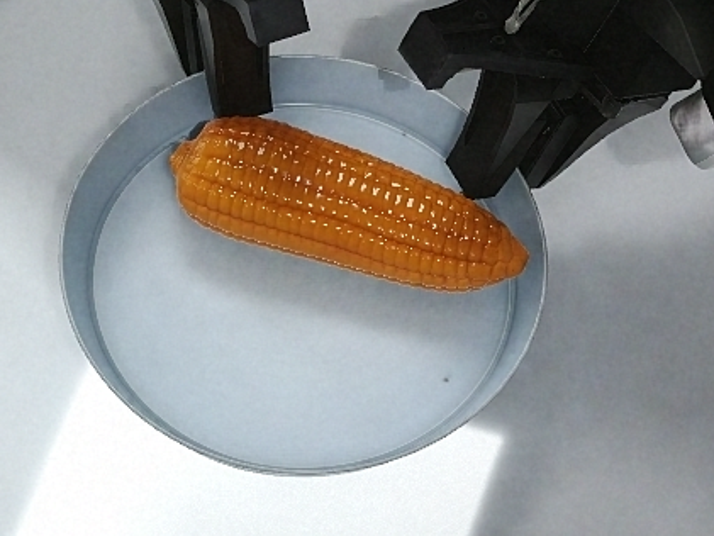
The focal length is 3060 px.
breadth of the orange corn: 4.3 cm
the orange corn actual length: 13.7 cm
the orange corn depth estimate: 111.2 cm
